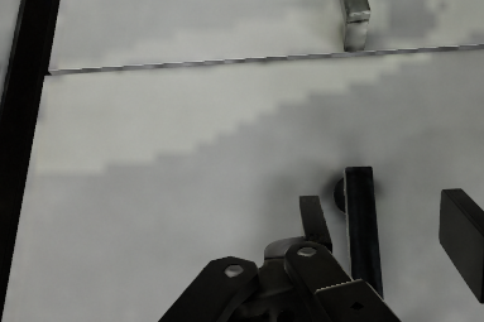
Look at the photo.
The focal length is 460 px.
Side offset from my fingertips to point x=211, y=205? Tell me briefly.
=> Probably 6.9 centimetres to the left.
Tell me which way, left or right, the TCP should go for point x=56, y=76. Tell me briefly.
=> left
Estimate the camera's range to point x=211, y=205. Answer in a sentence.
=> It's roughly 22.8 centimetres from the lens.
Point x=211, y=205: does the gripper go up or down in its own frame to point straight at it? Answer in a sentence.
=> Move down.
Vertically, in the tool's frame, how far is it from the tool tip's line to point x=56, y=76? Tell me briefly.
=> Approximately 3.6 centimetres up.
